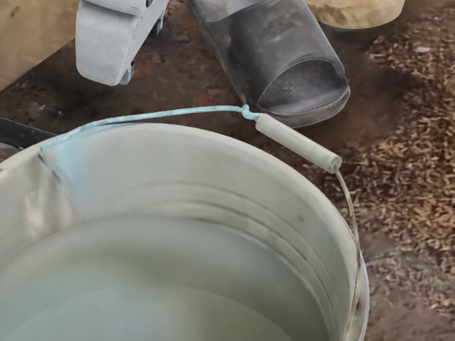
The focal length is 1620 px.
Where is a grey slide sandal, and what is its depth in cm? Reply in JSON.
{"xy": [293, 84], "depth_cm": 164.2}
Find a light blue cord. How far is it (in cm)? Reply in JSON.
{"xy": [85, 127], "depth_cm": 127.6}
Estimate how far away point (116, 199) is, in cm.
132.7
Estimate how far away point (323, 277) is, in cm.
125.1
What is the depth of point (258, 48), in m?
1.60
